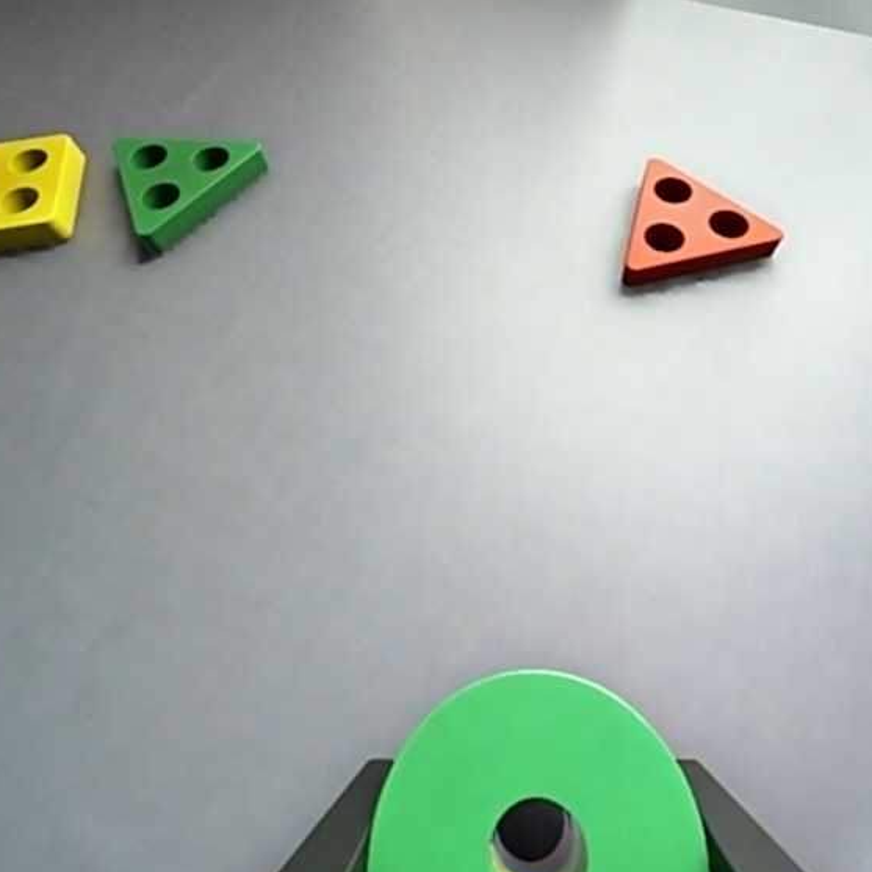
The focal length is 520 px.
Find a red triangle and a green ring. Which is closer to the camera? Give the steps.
Red triangle: at (661, 218), depth ≈ 16.6 cm
Green ring: at (590, 755), depth ≈ 7.3 cm
Comparison: 7.3 < 16.6
Closer to the camera: green ring
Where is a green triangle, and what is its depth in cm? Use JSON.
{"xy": [185, 168], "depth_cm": 17.7}
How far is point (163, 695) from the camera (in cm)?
11.5
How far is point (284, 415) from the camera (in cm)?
14.5
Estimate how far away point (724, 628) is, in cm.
12.0
